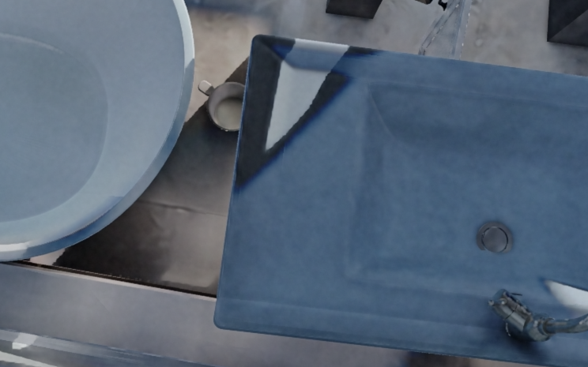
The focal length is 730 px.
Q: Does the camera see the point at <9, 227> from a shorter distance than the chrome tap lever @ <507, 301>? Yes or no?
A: No.
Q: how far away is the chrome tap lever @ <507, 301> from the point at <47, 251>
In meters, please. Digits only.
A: 0.83
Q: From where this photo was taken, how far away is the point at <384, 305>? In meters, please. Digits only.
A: 1.24
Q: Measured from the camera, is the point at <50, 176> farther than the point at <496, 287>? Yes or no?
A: Yes.
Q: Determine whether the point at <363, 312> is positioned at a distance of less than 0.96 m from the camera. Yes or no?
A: No.
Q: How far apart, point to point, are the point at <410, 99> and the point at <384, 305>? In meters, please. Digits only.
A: 0.37
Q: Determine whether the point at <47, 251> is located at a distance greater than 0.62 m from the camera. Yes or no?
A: Yes.
